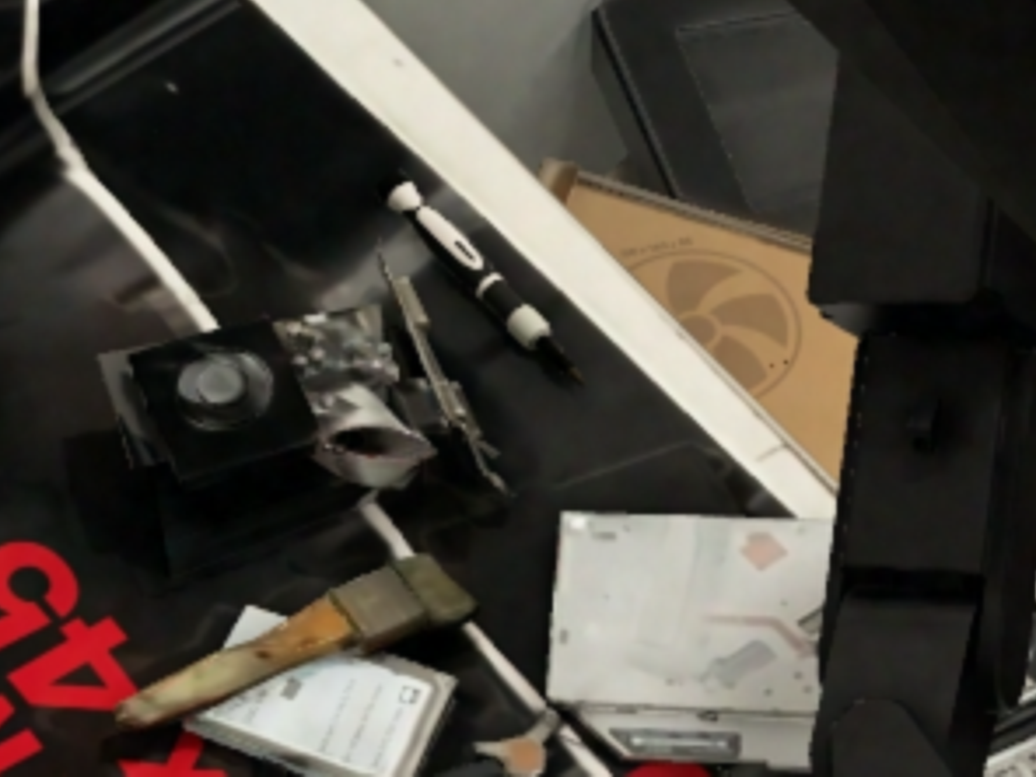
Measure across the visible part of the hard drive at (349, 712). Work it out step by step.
Actual size ≈ 10.8 cm
Endpoints: (203, 712), (454, 712)
Size in the image = 454 - 203 = 251 px
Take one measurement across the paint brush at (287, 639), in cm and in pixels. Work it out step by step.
Actual size ≈ 14.0 cm
Endpoints: (147, 686), (454, 584)
Size in the image = √((454 - 147)² + (686 - 584)²) = 324 px
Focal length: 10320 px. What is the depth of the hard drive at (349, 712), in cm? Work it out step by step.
Depth = focal length × actual size / size in the image = 10320 × 10.8 / 251 = 444.0 cm
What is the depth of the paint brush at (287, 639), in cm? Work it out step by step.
Depth = focal length × actual size / size in the image = 10320 × 14.0 / 324 = 445.9 cm
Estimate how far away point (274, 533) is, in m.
4.480
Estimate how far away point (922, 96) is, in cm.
266.5
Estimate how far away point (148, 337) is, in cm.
455.4
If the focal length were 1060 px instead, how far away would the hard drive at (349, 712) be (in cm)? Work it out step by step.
Depth = focal length × actual size / size in the image = 1060 × 10.8 / 251 = 45.6 cm
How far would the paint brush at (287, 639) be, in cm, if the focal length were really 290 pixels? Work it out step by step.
Depth = focal length × actual size / size in the image = 290 × 14.0 / 324 = 12.5 cm
